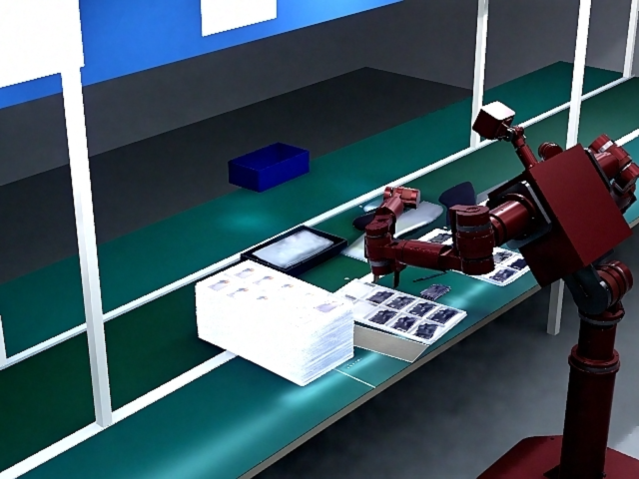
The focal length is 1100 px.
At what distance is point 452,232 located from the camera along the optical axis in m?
2.829

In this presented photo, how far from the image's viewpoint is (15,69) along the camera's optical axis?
254.7 centimetres

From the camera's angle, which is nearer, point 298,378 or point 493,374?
point 298,378

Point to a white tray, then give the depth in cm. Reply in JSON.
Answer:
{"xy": [370, 308], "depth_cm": 334.3}

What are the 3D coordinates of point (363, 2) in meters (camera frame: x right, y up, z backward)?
(0.141, 0.753, -3.477)

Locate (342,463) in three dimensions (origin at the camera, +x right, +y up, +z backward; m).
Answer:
(0.083, -0.794, -3.882)

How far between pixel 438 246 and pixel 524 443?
1.016 metres

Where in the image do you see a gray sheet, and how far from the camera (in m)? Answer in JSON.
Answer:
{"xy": [412, 352], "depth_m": 3.103}

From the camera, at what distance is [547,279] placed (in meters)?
2.995

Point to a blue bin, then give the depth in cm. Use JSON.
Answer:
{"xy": [280, 160], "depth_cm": 451.5}

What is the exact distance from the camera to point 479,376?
14.495 feet

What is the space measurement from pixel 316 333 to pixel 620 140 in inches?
93.98

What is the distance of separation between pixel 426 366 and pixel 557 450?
101.2cm

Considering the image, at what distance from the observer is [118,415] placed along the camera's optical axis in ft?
9.222

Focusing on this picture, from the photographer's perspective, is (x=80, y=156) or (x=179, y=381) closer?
(x=80, y=156)

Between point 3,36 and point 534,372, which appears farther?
point 534,372

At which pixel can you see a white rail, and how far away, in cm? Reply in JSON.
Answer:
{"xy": [189, 378], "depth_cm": 297.6}

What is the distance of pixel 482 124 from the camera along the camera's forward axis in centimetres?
307.6

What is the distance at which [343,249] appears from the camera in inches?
147.36

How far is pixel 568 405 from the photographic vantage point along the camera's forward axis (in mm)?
3198

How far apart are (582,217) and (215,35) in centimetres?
112.2
